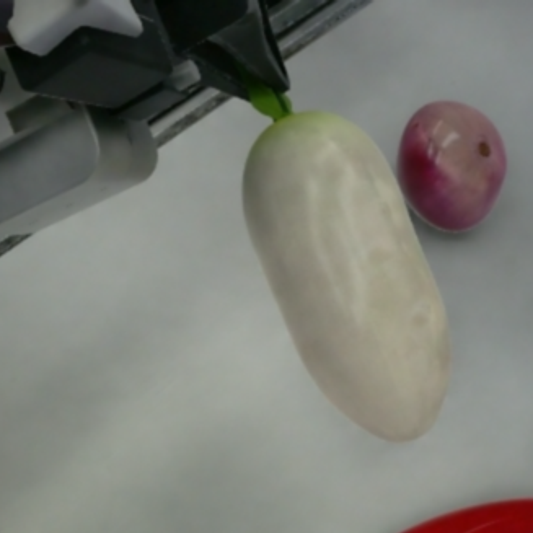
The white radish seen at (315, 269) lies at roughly 23.4 cm from the camera.
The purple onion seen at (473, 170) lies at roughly 44.4 cm from the camera.
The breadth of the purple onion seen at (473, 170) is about 7.3 cm.
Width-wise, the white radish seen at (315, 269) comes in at 5.6 cm.
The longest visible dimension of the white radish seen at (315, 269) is 14.3 cm.
